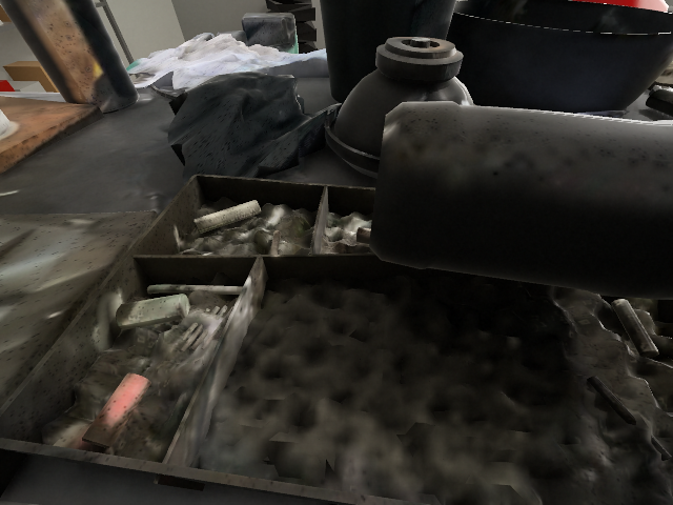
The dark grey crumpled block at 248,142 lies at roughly 274 mm from the camera.
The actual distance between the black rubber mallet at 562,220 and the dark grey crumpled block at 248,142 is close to 259 mm.
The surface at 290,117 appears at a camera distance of 299 mm.
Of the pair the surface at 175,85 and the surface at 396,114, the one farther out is the surface at 175,85.
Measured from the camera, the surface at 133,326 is 143 mm away.
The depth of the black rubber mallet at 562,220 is 90 mm.
